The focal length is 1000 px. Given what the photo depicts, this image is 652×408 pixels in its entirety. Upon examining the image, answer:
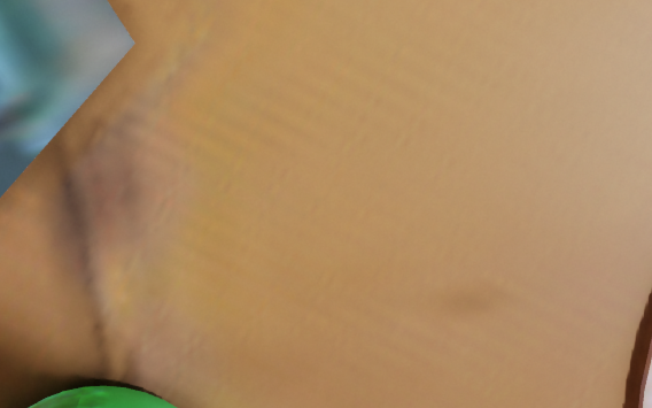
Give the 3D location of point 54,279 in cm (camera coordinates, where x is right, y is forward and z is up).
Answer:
(-3.0, 10.8, -0.8)

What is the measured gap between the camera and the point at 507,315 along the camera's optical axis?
0.377 feet

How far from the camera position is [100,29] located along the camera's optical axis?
0.100 m

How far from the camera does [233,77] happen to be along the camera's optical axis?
10.6 cm

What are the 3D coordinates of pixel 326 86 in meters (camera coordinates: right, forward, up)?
(0.000, 0.107, 0.012)

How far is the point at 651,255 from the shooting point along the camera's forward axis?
0.379 feet

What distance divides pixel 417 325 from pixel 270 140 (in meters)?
0.027

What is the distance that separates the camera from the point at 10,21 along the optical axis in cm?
9.9

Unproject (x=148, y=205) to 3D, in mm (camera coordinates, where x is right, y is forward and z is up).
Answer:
(-19, 107, 0)

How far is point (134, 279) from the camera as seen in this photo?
109mm

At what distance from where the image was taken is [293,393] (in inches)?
4.49

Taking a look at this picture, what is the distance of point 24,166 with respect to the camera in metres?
0.102

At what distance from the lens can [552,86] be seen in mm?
110

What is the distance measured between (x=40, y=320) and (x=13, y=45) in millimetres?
30
